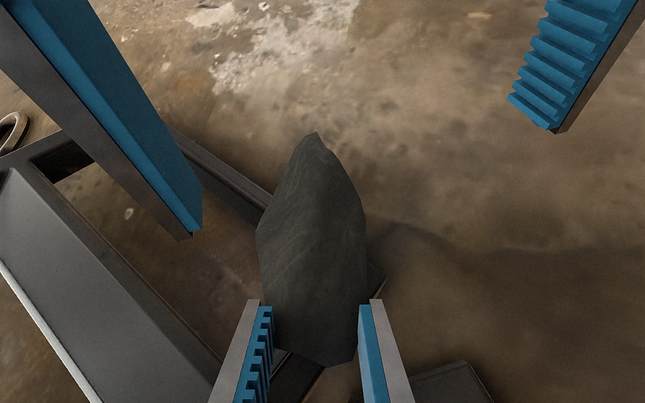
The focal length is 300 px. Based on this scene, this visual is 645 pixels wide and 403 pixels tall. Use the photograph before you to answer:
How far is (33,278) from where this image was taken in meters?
0.159

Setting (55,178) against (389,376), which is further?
(55,178)

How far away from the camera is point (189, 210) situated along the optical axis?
0.066m

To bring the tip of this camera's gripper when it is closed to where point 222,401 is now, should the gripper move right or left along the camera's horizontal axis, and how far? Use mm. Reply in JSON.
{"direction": "left", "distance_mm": 18}

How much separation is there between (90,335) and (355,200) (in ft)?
0.458

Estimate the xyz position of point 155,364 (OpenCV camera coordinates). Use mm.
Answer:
(-71, 69, 127)

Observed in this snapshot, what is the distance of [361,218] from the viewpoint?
0.113 metres

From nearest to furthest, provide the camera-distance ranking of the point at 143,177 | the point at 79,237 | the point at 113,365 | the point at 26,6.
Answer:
the point at 26,6, the point at 143,177, the point at 113,365, the point at 79,237

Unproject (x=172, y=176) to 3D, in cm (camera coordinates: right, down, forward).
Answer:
(-3.1, -0.5, 6.2)

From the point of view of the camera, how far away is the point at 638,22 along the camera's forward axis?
60 mm

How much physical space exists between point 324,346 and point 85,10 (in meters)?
0.090

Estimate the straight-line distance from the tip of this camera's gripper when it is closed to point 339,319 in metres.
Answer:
0.008

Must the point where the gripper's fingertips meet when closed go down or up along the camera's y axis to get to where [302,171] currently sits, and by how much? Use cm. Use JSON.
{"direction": "up", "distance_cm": 4.9}

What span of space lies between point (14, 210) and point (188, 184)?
0.181 m

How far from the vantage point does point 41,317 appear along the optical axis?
0.150 meters

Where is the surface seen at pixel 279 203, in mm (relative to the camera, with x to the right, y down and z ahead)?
(-18, 1, 124)

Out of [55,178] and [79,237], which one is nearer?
[79,237]

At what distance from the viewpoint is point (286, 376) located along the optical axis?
0.120m

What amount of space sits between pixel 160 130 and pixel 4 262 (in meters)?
0.185

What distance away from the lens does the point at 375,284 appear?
14.6cm

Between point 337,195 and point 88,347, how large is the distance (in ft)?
0.450

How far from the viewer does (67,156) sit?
0.199 m

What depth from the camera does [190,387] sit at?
12.0cm

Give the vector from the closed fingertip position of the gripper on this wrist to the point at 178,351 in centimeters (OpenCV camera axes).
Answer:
(-5.8, 2.6, 3.5)

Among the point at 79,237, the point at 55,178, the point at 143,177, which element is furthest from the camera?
the point at 55,178

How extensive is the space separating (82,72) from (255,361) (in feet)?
0.208

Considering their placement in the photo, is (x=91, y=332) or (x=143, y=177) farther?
(x=91, y=332)
